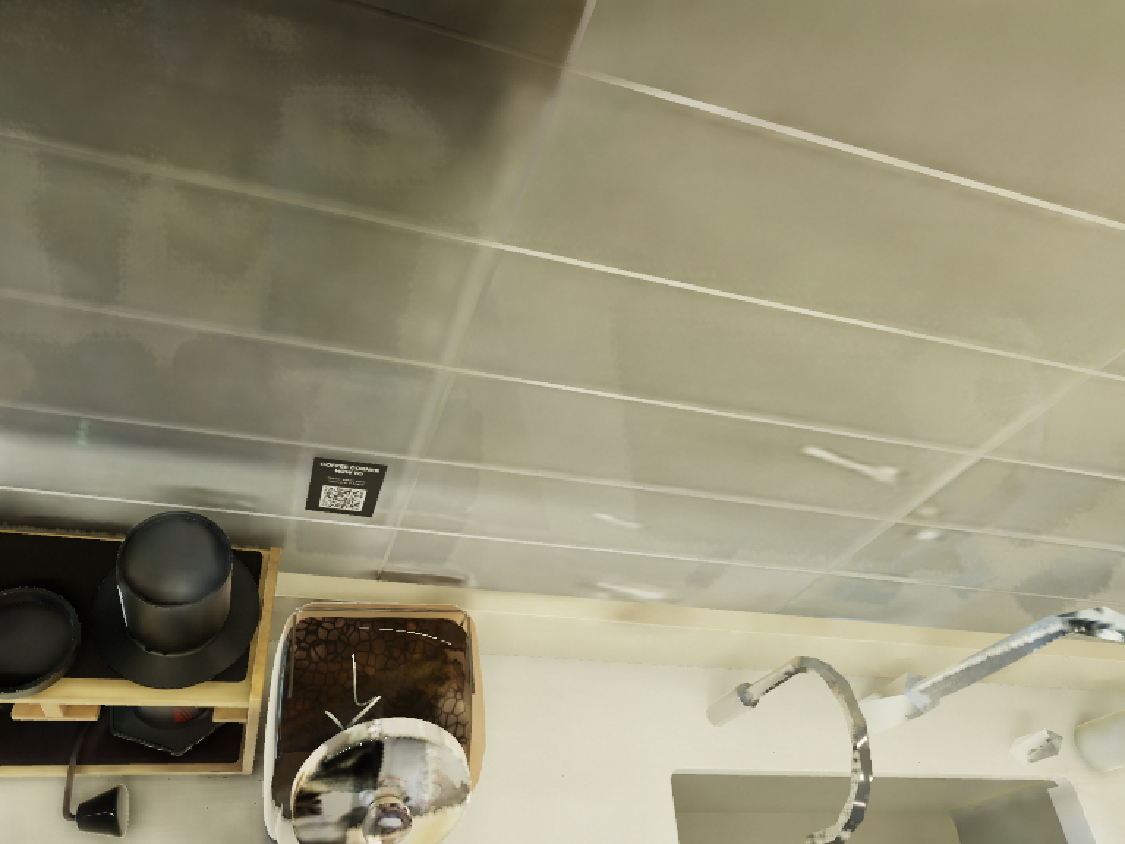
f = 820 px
Q: Width of the black flared cylinder please. Measure in centimeters. Leave out the unit.
A: 10.8
Q: How far away from the viewer does the black flared cylinder sit, in centimeters? Leave out the unit.
A: 52.6
